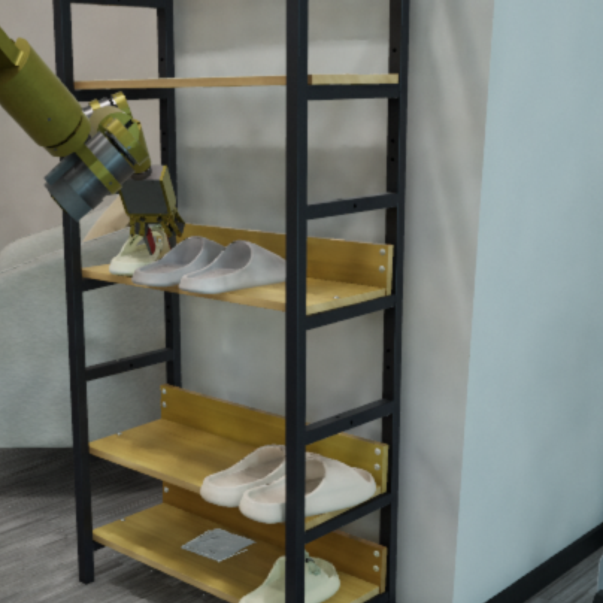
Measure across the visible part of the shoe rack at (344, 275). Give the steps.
Real size ~ 66.1 cm
Edges: (69, 345), (401, 345)
Size in pixels = 401 - 69 = 332 px
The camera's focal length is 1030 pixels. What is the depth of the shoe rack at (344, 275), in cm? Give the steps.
Distance from the camera = focal length * real size / size in pixels = 1030 * 66.1 / 332 = 205.1 cm
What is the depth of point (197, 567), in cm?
206.5
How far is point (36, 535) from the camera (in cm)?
248.6
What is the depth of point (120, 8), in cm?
326.0
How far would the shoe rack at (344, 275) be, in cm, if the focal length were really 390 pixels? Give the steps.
Distance from the camera = focal length * real size / size in pixels = 390 * 66.1 / 332 = 77.6 cm
